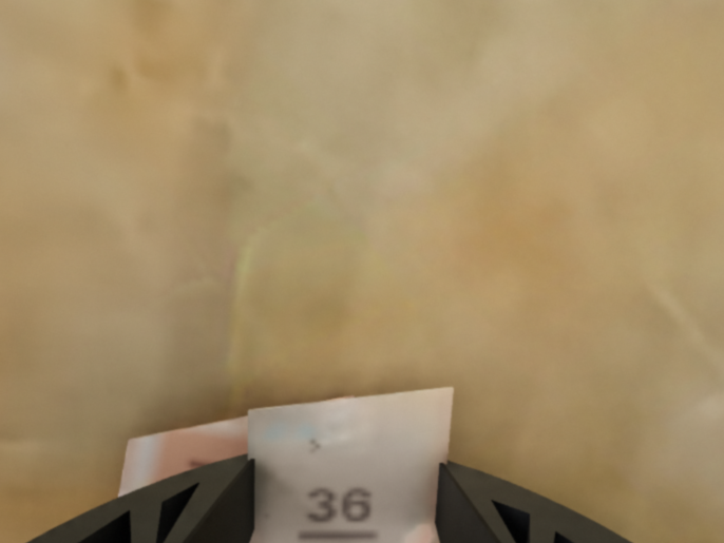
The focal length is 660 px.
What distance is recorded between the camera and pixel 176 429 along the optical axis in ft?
0.428

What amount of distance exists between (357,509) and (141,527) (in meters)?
0.041

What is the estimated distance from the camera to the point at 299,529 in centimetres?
11.1

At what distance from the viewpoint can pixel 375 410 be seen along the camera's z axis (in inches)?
4.19

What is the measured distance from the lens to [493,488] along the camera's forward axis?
9.9cm

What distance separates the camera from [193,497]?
9.1 centimetres

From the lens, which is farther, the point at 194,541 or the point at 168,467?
the point at 168,467

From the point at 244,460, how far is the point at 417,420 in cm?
2.9

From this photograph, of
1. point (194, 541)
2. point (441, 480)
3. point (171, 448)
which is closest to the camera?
point (194, 541)

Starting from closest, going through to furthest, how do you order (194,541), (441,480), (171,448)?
1. (194,541)
2. (441,480)
3. (171,448)

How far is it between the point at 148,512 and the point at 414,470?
4.4 centimetres

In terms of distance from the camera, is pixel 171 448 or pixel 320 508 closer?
pixel 320 508

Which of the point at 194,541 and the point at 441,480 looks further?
the point at 441,480

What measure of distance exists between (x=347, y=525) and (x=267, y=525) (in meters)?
0.013

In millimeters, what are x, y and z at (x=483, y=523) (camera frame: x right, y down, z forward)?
(16, 33, 85)

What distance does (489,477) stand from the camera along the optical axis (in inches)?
4.09

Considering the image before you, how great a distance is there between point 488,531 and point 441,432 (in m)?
0.027

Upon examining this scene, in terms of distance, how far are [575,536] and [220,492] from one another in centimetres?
4.8

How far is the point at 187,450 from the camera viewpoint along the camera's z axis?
13.1cm

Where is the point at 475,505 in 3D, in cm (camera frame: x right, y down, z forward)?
(1.6, 3.3, 9.2)

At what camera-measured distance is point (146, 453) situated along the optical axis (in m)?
0.130

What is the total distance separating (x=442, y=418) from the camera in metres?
0.108

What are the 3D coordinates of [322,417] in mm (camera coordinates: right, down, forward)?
(-6, 24, 106)
